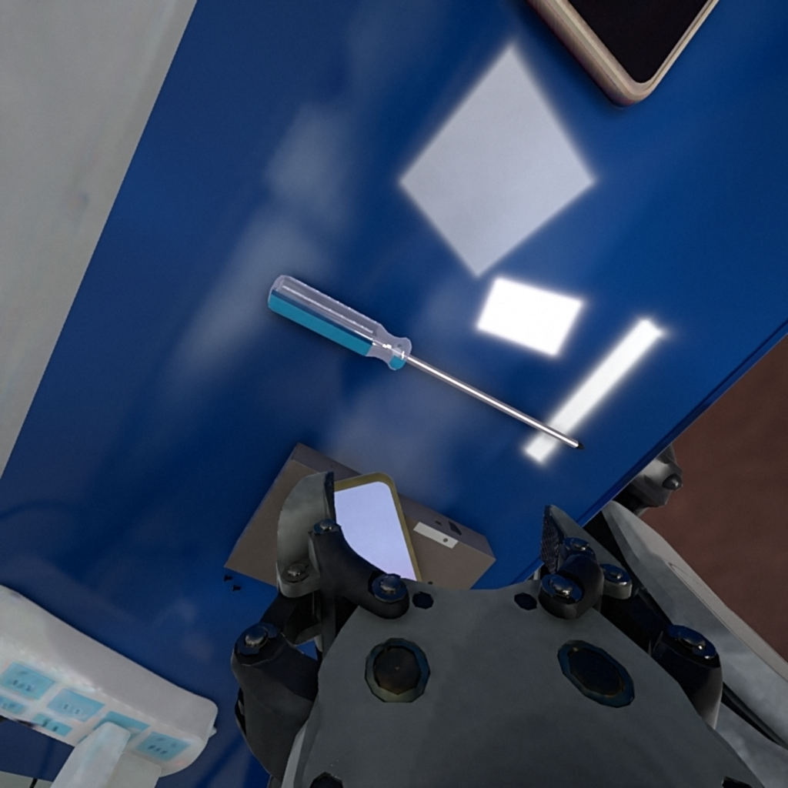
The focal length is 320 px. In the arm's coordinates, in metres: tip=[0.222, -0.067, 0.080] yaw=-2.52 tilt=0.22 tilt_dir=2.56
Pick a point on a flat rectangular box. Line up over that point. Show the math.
Flat rectangular box: pixel (420, 518)
Going straight down, the gripper lands at: (411, 439)
Offset right in the image ≈ 0.005 m
Offset up in the image ≈ -0.055 m
Image right, in the arm's axes = (cos(yaw), sin(yaw)) = (cos(-2.52), sin(-2.52)) = (-0.813, -0.582)
Image up, in the arm's axes = (-sin(yaw), cos(yaw)) = (0.582, -0.813)
Move = offset right × image right + offset up × image up = 0.005 × (-0.813, -0.582) + (-0.055) × (0.582, -0.813) = (-0.036, 0.042) m
Target = tip + move = (0.222, -0.067) + (-0.036, 0.042) = (0.186, -0.025) m
Distance to move = √((-0.036)² + 0.042²) = 0.055 m
Lined up already (within 0.02 m)? 0.055 ≥ 0.02, so no
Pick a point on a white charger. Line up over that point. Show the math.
White charger: pixel (95, 769)
Going straight down, the gripper lands at: (411, 439)
Offset right in the image ≈ -0.250 m
Offset up in the image ≈ -0.244 m
Image right, in the arm's axes = (cos(yaw), sin(yaw)) = (cos(-2.52), sin(-2.52)) = (-0.813, -0.582)
Image up, in the arm's axes = (-sin(yaw), cos(yaw)) = (0.582, -0.813)
Move = offset right × image right + offset up × image up = -0.250 × (-0.813, -0.582) + (-0.244) × (0.582, -0.813) = (0.061, 0.344) m
Target = tip + move = (0.222, -0.067) + (0.061, 0.344) = (0.283, 0.277) m
Distance to move = √(0.061² + 0.344²) = 0.349 m
Lined up already (within 0.02 m)? 0.349 ≥ 0.02, so no
